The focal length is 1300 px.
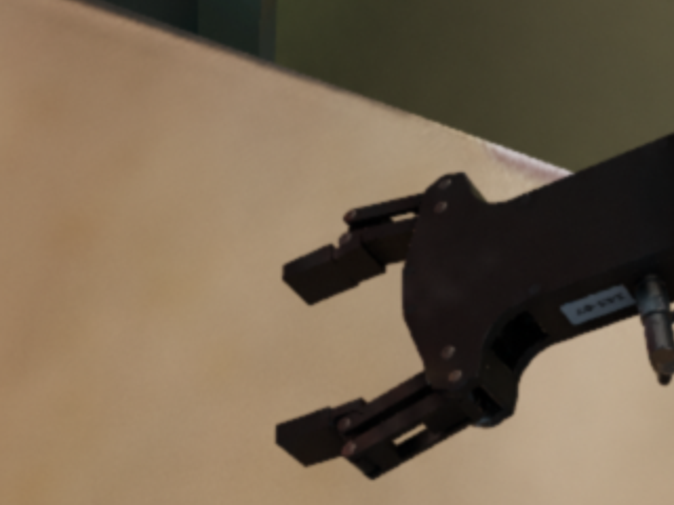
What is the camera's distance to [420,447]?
1.315ft

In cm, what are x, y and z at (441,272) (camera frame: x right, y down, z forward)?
(3.3, 0.6, 41.5)

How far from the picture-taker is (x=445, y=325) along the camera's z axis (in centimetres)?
40.1

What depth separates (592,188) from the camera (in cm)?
39.9

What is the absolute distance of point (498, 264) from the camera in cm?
40.3

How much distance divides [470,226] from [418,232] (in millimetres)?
20

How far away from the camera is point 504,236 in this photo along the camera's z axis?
40.9cm

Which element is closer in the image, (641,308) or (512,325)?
(641,308)

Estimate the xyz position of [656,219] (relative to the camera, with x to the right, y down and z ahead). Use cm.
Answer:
(9.2, -0.9, 37.8)

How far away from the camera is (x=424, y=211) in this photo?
43.6 cm

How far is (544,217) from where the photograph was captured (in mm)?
404

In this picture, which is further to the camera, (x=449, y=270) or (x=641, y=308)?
(x=449, y=270)

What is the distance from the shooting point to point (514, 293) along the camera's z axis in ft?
1.29

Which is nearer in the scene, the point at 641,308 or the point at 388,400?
the point at 641,308

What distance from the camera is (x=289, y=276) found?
0.46 meters

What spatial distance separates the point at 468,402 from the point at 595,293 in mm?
50

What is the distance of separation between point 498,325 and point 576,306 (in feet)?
0.08

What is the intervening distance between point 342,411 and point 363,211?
3.30 inches

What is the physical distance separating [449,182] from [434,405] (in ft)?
0.28

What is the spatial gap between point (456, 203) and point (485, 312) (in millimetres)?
50

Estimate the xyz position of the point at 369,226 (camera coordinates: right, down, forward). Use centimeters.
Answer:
(1.2, -0.9, 46.3)
